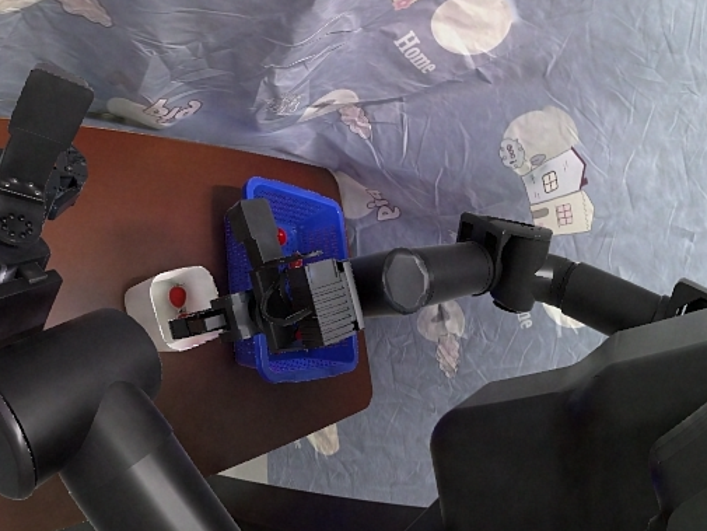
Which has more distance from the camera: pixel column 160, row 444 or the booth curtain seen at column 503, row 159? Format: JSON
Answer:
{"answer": "booth curtain seen at column 503, row 159"}
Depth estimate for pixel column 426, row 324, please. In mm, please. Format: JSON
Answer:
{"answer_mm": 1057}
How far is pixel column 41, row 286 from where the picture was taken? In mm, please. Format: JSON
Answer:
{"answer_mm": 216}
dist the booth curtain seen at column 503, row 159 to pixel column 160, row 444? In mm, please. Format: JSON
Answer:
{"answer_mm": 742}
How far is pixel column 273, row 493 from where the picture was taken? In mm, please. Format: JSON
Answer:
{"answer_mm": 667}
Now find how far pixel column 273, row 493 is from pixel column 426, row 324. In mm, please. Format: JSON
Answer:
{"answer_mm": 545}
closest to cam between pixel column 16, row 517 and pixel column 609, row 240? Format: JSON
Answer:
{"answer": "pixel column 16, row 517"}
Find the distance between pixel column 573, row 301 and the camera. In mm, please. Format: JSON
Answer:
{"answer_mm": 597}
